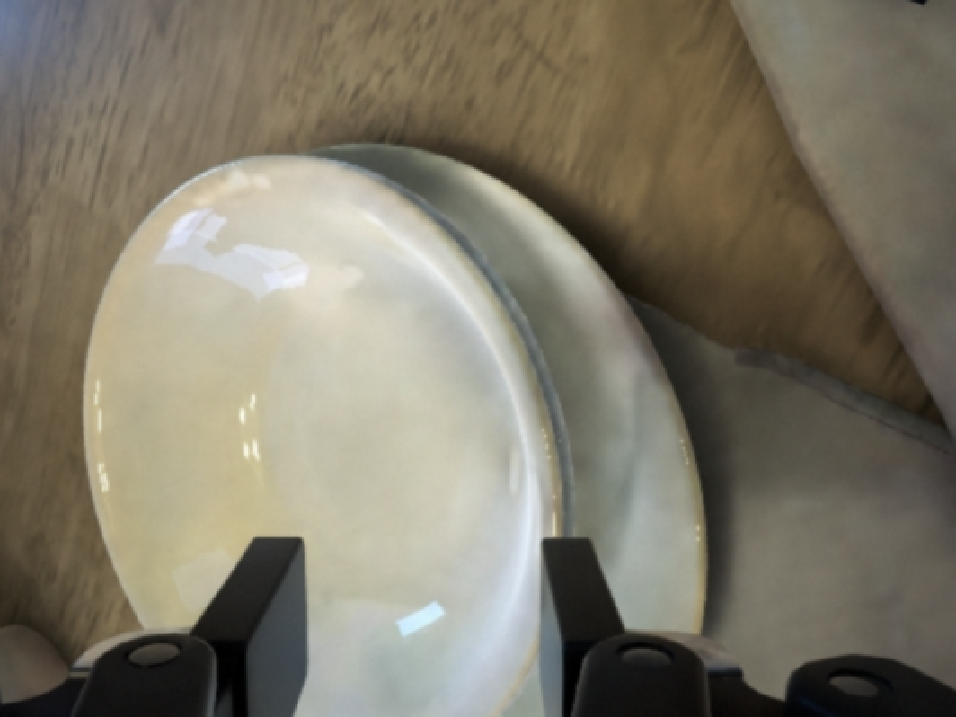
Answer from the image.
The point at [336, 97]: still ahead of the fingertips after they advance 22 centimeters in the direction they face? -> No.
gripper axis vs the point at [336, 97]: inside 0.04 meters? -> No.
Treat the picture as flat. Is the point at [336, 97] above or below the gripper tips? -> Above.
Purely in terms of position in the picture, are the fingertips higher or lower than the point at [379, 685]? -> Higher.
